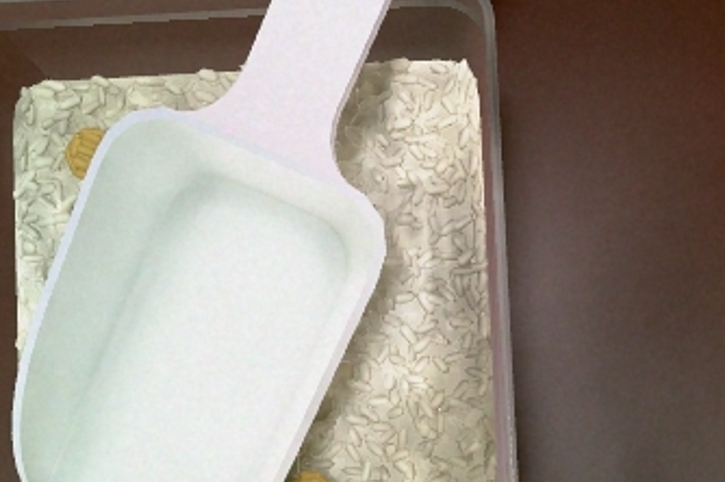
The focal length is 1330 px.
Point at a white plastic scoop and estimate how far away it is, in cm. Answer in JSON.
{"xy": [137, 383], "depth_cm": 25.2}
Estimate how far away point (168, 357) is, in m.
0.252
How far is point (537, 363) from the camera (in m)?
0.346
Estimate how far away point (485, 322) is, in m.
0.261
